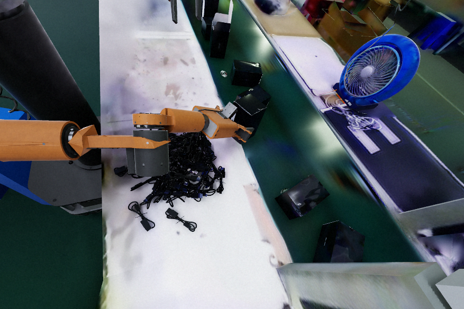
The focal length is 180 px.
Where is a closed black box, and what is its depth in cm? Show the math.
Position in the image: (299, 201)
Edges: (283, 211), (321, 184)
Size in pixels = √((321 − 283)² + (211 − 184)²) = 47 px
Actual size ≈ 13.2 cm
Distance = focal length × actual size ÷ size in pixels = 180 × 13.2 ÷ 47 = 50.6 cm
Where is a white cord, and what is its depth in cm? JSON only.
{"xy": [361, 121], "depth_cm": 76.6}
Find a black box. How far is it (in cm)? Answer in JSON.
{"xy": [218, 39], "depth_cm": 76.9}
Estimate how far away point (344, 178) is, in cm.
63.1
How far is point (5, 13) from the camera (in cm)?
36.3
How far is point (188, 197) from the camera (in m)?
0.462
